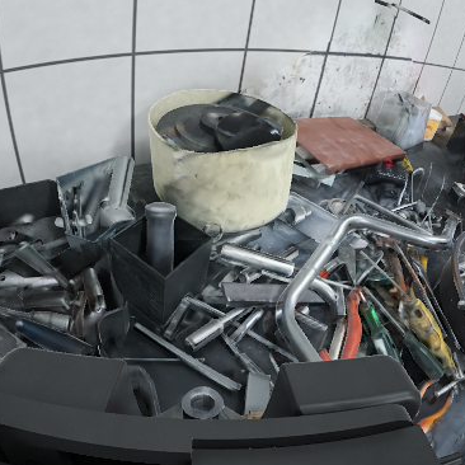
Check: the flat metal strip near column 146, row 334 lies to the left of the end effector?
yes
Relative to the hand, does the chrome handlebar near column 299, row 282 fall on the left or right?
right
How far away from the viewer does the flat metal strip near column 146, row 334 sit?
389 millimeters
how much further does the gripper need to advance to be level with the chrome handlebar near column 299, row 282
259 millimeters
